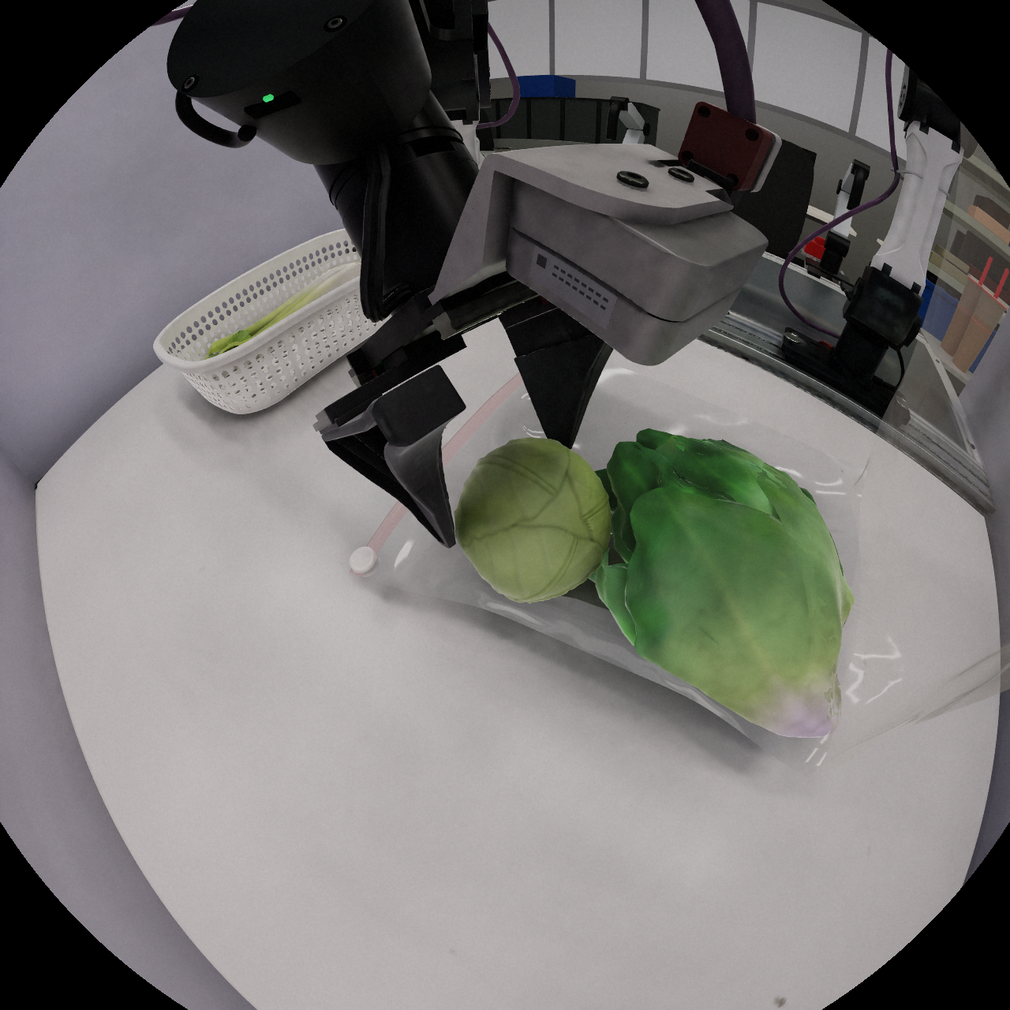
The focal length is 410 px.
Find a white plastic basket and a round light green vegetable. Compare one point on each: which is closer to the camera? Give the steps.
White plastic basket: at (287, 324), depth ~ 30.0 cm
Round light green vegetable: at (554, 542), depth ~ 18.7 cm
Depths: 18.7 < 30.0
Answer: round light green vegetable
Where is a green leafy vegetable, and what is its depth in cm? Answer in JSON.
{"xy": [717, 548], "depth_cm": 15.1}
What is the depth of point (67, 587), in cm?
23.5
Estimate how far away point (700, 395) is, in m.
0.353
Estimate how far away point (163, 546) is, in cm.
26.5
